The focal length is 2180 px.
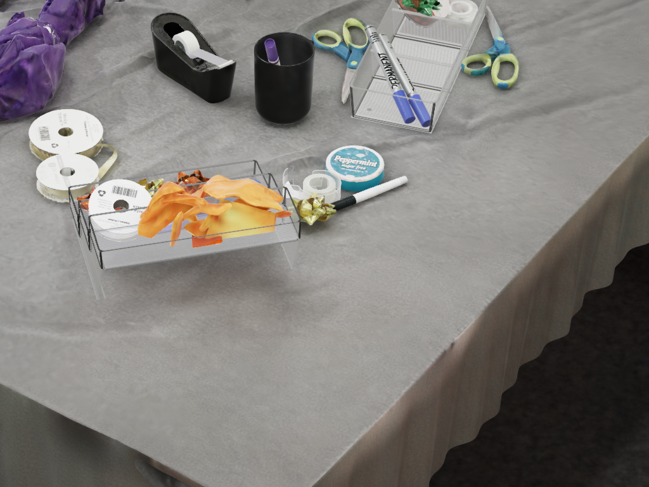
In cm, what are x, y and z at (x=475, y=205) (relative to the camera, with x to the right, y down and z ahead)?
(19.9, -5.0, 288.1)

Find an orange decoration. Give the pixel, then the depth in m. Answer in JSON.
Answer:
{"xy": [221, 216], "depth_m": 2.656}

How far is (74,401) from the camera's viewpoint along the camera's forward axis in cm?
256.7

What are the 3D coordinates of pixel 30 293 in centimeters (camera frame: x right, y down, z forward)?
(-36.6, 6.3, 271.6)

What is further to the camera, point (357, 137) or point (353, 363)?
point (357, 137)

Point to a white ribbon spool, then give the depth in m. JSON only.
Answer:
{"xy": [78, 171], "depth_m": 2.880}

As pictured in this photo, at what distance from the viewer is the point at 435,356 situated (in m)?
2.65

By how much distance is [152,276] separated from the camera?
9.016 ft

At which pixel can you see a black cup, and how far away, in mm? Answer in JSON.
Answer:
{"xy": [294, 76], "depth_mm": 2950}

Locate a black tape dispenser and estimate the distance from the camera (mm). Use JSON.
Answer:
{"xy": [218, 82], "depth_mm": 3017}

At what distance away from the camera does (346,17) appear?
3.23 meters

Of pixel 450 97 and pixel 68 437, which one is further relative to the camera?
pixel 450 97

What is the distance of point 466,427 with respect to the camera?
285.5 cm

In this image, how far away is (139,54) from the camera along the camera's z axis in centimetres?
311.2

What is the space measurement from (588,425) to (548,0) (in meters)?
0.75

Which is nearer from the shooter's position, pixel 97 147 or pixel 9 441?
pixel 9 441

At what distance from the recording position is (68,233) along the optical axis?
2.81 meters

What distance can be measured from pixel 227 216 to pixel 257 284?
0.408ft

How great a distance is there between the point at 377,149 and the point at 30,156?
469mm

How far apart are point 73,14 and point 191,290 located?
1.917 ft

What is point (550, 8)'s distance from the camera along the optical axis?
3262mm
